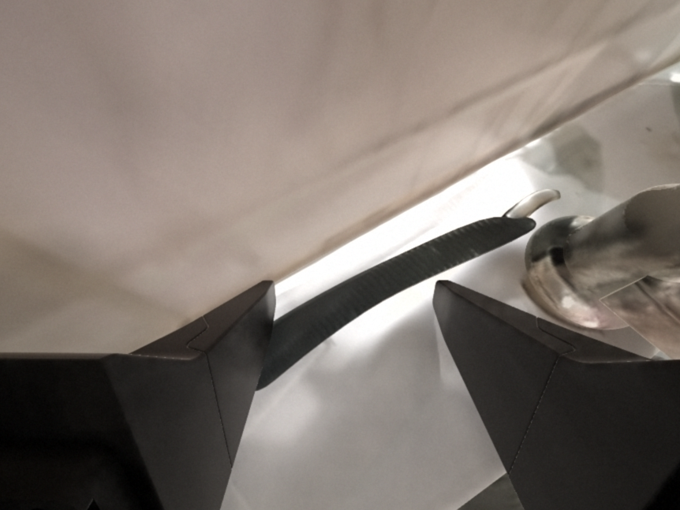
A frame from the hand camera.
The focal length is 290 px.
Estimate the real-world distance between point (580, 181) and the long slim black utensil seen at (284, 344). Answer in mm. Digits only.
147
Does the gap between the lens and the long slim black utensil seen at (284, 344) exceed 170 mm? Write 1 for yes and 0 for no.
0
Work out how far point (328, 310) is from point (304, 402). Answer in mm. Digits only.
33
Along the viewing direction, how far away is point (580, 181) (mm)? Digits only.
142
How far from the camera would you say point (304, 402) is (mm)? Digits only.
99
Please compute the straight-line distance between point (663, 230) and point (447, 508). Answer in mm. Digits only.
100
